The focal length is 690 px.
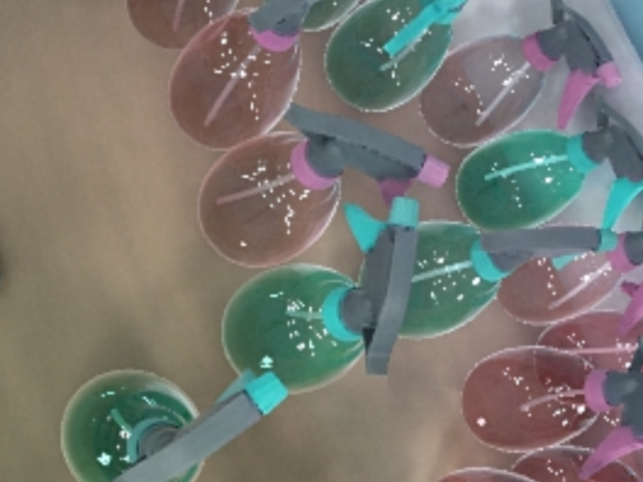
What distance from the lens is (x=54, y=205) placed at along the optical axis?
462 mm

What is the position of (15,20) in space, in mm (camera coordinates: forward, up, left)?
(475, 160, 236)

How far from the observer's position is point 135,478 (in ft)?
0.94

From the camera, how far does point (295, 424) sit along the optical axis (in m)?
0.50

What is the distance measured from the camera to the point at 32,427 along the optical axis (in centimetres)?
42.3

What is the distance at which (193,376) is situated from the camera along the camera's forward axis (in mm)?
478

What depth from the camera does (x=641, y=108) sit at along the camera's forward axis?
49.9 cm

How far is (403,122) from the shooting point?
0.60m

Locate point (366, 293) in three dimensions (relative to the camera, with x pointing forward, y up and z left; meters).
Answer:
(0.364, -0.028, -0.023)

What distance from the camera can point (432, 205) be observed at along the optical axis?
23.47 inches

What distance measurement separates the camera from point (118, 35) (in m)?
0.51

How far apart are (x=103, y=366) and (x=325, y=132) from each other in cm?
22.6

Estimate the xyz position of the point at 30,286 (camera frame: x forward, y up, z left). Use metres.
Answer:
(0.444, -0.034, 0.197)
